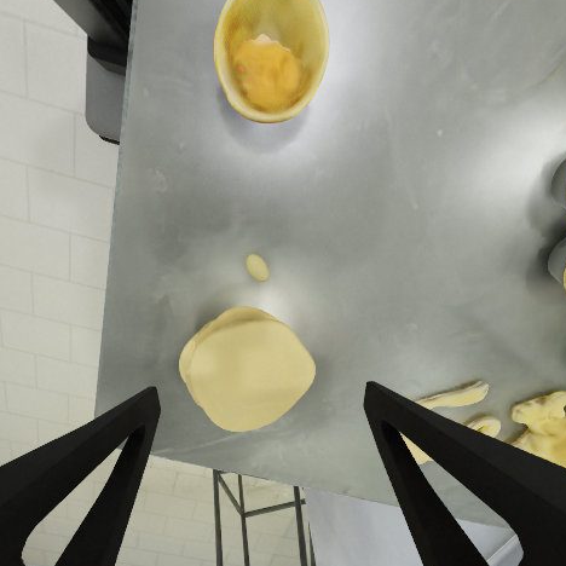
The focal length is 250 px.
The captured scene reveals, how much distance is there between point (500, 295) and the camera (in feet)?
0.644

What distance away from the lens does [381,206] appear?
16.6 centimetres

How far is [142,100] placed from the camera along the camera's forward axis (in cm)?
13.0

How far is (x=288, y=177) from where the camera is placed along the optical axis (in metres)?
0.153

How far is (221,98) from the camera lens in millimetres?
136

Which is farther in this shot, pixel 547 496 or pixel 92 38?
pixel 92 38

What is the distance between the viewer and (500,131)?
0.534ft

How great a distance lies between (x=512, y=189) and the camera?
0.571ft

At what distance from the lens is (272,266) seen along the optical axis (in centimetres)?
16.8

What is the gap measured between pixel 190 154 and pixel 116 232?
0.068 metres

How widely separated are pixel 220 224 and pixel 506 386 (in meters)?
0.255

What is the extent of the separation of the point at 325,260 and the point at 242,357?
83 millimetres

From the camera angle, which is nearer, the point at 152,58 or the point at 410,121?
the point at 152,58

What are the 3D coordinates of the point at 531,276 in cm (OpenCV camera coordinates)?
(15.9, -0.3, 19.5)

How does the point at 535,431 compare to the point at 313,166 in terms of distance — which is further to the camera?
the point at 535,431

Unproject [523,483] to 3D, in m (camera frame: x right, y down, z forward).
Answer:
(0.043, 0.038, 0.052)

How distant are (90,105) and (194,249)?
2.844 ft
